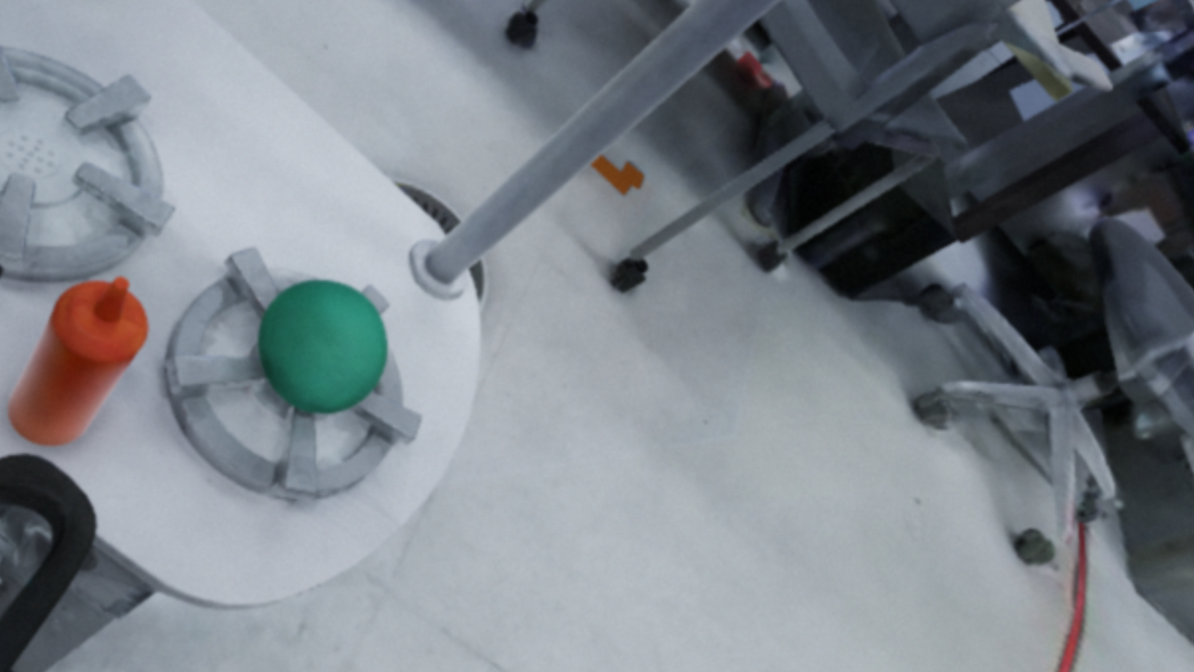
How broad is the green ball at pixel [314, 340]? Answer: 6.4 cm
Quick one: depth of the green ball at pixel [314, 340]? Answer: 41.9 cm
Need the farther of the orange squeeze bottle at pixel [62, 384] and the office chair at pixel [1173, 360] from the camera. Answer: the office chair
